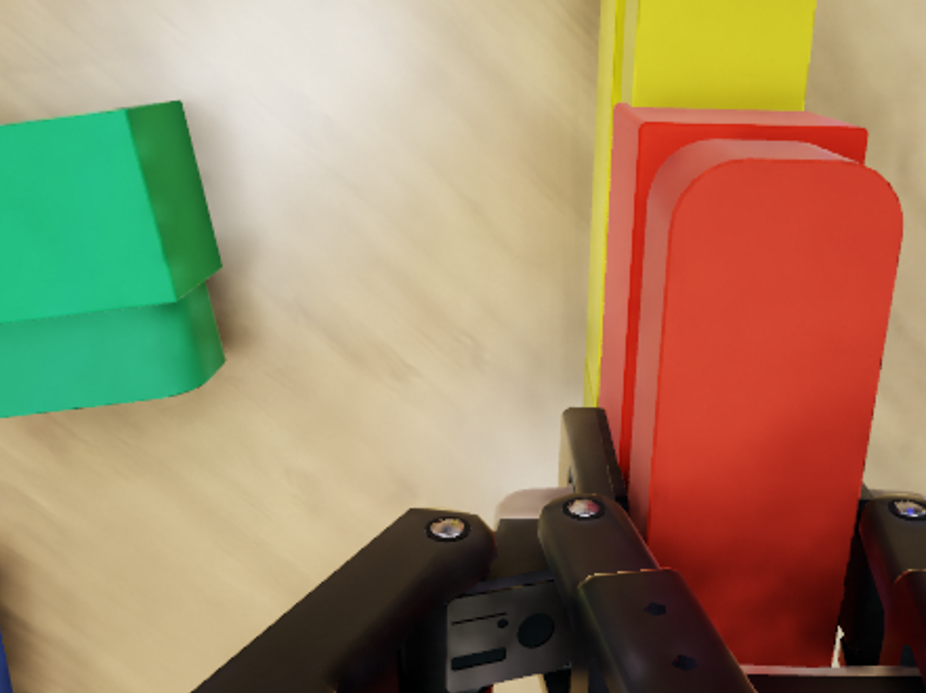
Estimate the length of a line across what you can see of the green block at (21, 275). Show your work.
Real size ~ 5.9 cm
Edge pixels: (2, 124), (40, 413)
Size in the image = sqrt((40 - 2)**2 + (413 - 124)**2) = 291 px
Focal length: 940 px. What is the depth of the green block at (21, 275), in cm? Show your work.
Depth = focal length * real size / size in the image = 940 * 5.9 / 291 = 19.1 cm
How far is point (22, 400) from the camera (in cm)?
19.8
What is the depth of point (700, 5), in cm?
14.6
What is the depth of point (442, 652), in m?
0.119
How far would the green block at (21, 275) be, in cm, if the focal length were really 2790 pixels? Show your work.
Depth = focal length * real size / size in the image = 2790 * 5.9 / 291 = 56.6 cm
